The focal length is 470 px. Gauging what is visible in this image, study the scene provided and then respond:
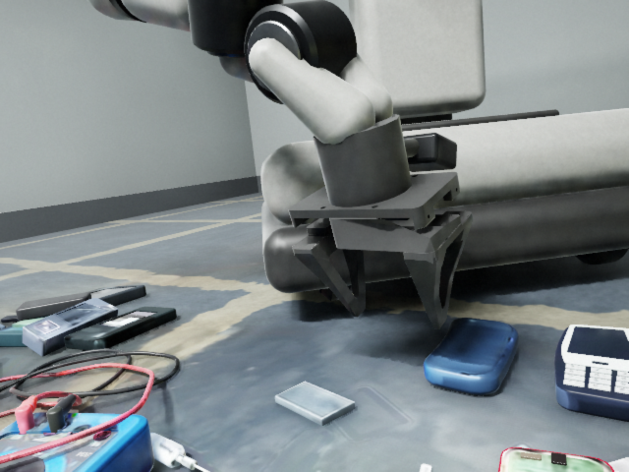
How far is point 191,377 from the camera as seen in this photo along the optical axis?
0.41 meters

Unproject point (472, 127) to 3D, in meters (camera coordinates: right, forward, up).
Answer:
(0.167, 0.497, 0.115)

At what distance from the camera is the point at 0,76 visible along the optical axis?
160.5cm

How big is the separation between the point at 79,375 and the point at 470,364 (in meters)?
0.35

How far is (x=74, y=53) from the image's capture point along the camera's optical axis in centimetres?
183.6

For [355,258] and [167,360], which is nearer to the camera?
[355,258]

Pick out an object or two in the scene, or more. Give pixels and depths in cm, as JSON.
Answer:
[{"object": "black lead plug", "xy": [59, 415], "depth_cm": 27.8}, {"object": "thin grey slab", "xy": [318, 399], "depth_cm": 33.3}, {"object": "grey-blue phone", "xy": [96, 311], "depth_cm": 56.0}]

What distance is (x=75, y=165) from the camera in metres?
1.84

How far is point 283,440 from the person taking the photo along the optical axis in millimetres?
300

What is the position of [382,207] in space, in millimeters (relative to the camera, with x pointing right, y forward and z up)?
(41, 280, 17)

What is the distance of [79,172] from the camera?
1850 millimetres

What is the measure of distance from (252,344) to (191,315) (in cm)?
14.7

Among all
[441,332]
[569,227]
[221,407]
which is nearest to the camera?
[221,407]

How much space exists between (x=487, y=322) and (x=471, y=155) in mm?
170

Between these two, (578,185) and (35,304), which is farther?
(35,304)

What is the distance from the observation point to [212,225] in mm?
1450

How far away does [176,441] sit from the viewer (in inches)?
12.25

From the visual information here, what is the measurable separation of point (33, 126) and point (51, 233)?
1.287ft
